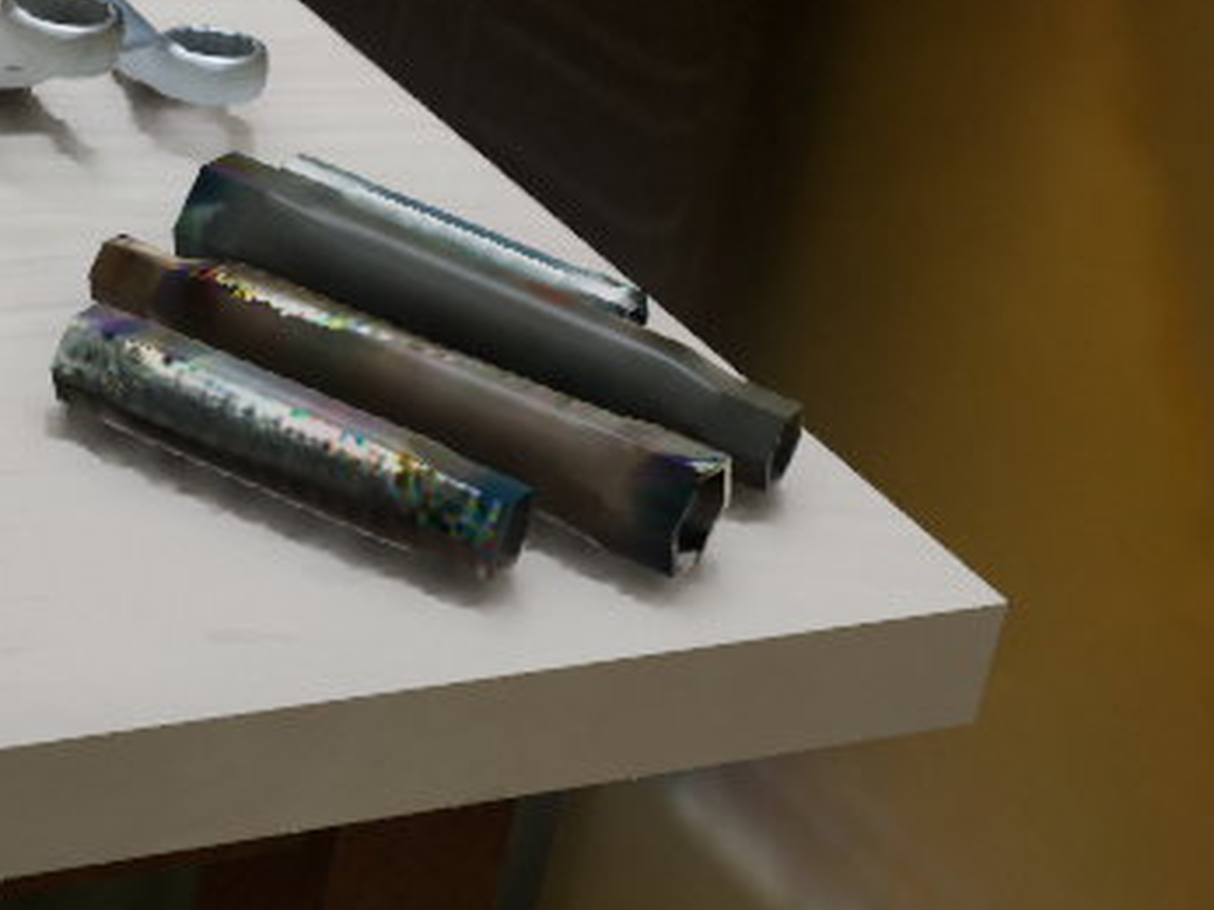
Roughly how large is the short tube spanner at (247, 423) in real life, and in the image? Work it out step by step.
Actual size ≈ 8.8 cm
Opposite edges: (59, 344), (524, 539)
Size in pixels = √((524 - 59)² + (539 - 344)²) = 504 px
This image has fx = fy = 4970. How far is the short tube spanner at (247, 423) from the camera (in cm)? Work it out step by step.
Depth = focal length · actual size / size in pixels = 4970 · 8.8 / 504 = 86.8 cm
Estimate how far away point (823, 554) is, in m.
0.871
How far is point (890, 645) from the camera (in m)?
0.858
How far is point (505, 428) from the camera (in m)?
0.853
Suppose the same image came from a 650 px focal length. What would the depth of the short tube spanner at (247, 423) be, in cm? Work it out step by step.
Depth = focal length · actual size / size in pixels = 650 · 8.8 / 504 = 11.3 cm
